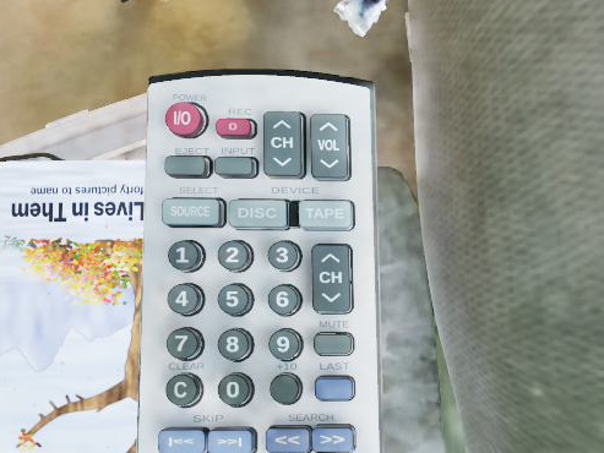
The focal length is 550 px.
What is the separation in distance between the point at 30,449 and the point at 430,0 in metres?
0.240

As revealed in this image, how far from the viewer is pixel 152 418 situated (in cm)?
11.1

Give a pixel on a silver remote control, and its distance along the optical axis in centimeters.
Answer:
(302, 154), 11.8 centimeters

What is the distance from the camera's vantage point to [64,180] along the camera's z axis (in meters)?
0.230

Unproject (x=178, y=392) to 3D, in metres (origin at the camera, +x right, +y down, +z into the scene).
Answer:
(-0.025, 0.033, 0.110)

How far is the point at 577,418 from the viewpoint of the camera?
0.158 meters

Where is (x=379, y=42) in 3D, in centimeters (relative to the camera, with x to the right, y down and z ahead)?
(11.0, -27.0, 81.1)

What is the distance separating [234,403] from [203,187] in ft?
0.146

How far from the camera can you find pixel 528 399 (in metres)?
0.169

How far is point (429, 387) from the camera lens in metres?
0.248

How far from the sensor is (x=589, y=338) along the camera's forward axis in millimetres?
153

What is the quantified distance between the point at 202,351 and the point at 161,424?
0.053 feet

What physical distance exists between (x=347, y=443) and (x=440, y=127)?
0.393 ft

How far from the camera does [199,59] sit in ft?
2.603

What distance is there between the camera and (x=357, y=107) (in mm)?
122
